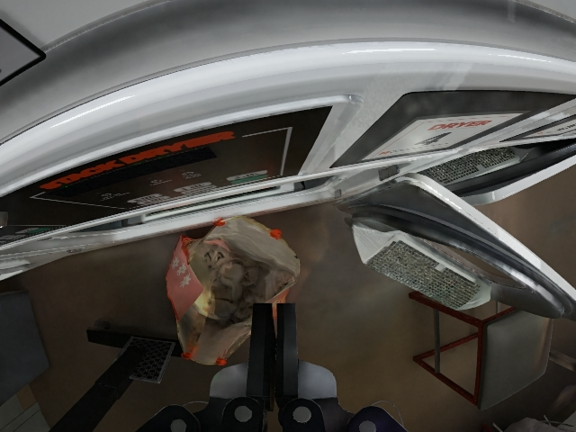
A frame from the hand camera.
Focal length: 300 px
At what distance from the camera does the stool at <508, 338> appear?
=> ~669mm
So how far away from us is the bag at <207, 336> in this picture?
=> ~945mm
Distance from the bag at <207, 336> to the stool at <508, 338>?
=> ~993mm
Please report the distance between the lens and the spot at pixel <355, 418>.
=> ~69mm
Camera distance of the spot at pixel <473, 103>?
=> ~102mm
